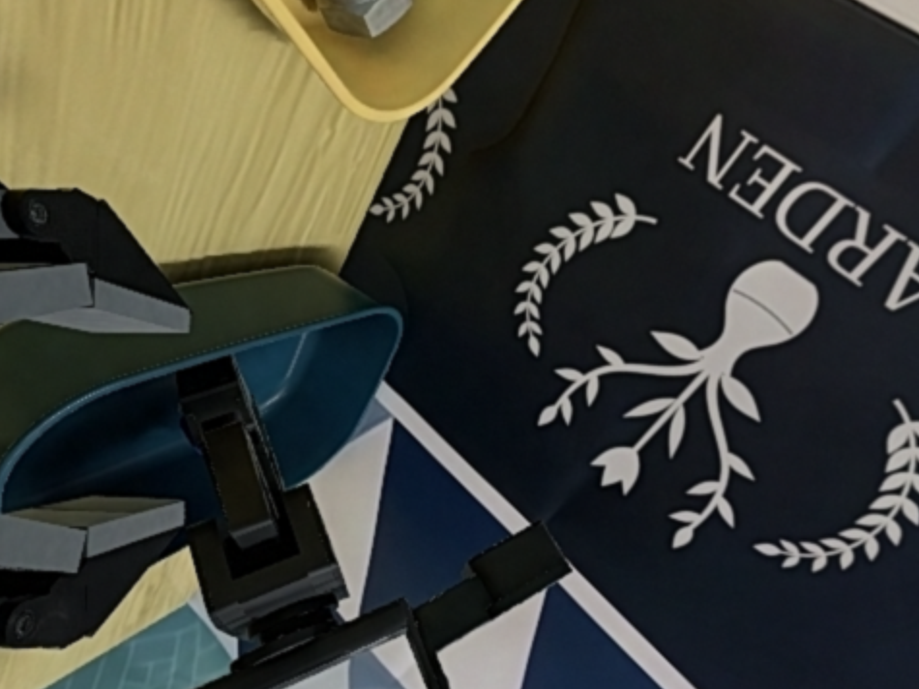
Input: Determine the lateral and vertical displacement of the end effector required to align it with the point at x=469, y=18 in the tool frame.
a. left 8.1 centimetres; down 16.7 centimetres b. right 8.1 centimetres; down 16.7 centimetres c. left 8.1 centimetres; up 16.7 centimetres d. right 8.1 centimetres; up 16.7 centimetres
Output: d.
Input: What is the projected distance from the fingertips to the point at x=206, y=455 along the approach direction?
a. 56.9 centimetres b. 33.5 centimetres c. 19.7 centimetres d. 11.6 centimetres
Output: d.
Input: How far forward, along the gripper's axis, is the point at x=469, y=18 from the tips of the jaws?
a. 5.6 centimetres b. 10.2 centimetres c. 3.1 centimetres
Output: b.
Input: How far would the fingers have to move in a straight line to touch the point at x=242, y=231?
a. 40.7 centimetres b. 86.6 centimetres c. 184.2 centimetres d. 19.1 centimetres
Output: d.
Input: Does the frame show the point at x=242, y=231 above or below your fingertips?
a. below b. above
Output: b.
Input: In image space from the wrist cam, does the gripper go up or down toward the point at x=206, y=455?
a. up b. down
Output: b.
